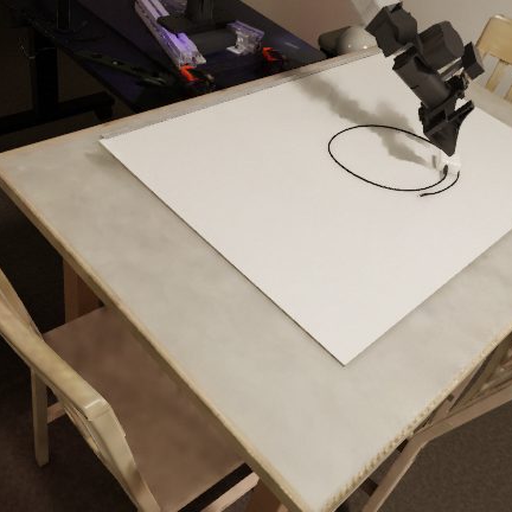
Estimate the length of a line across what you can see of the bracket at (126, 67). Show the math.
Physical size ≈ 21.4 cm
Edges: (74, 52), (168, 80)
Size in pixels = √((168 − 74)² + (80 − 52)²) = 98 px
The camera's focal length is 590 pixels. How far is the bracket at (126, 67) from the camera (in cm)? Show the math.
Depth = focal length × physical size ÷ size in pixels = 590 × 21.4 ÷ 98 = 128.8 cm
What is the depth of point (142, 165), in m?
1.029
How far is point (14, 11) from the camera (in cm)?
135.4
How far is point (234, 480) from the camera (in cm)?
146.0
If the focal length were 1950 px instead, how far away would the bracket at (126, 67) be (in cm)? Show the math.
Depth = focal length × physical size ÷ size in pixels = 1950 × 21.4 ÷ 98 = 425.8 cm
